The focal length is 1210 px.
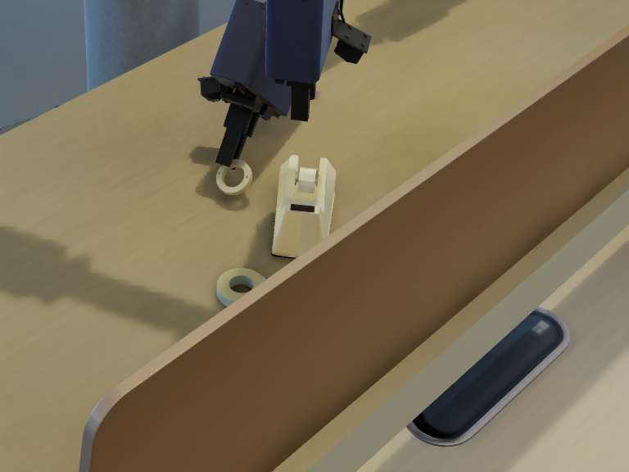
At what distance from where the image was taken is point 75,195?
49.40 inches

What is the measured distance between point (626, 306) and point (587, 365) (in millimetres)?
97

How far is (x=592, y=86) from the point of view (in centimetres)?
95.0

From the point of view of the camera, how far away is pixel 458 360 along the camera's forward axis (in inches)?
38.19

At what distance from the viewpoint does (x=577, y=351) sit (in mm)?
1134

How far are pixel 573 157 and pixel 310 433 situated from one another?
0.329 metres

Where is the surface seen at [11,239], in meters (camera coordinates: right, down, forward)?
(-0.301, 0.004, 1.197)

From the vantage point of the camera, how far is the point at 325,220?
47.29 inches

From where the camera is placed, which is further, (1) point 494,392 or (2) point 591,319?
(2) point 591,319

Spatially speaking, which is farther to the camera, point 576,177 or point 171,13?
point 171,13

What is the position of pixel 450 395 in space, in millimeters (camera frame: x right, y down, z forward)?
(121, 143, 1081)

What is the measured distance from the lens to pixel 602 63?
37.10 inches

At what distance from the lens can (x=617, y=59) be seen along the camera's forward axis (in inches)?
37.91

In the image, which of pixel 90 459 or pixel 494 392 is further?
pixel 494 392

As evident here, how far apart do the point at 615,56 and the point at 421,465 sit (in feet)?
1.223

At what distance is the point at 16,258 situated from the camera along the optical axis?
3.863ft

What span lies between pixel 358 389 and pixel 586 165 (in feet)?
0.988
